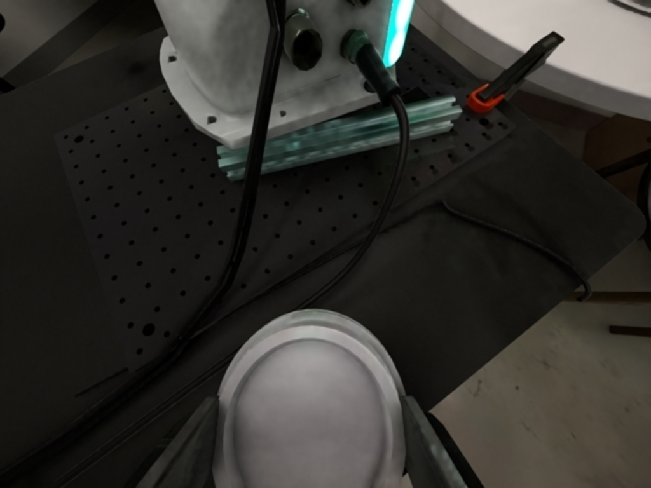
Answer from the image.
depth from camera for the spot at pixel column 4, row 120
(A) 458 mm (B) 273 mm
B
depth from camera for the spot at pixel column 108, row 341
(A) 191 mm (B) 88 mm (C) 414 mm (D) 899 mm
A
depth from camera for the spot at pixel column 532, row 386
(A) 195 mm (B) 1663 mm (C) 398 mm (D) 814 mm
D
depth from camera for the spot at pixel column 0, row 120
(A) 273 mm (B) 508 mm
A
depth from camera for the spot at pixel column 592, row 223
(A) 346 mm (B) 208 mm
B
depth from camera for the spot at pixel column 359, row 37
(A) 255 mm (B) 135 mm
B
